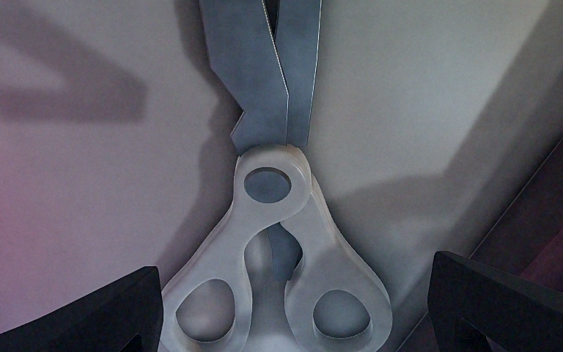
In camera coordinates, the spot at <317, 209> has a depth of 15.0 centimetres.
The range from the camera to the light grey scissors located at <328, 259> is 16.5 centimetres.
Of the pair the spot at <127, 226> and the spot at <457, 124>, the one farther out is the spot at <127, 226>.
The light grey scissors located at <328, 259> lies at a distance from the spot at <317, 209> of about 2.6 centimetres.
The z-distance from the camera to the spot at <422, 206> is 16.3 centimetres.
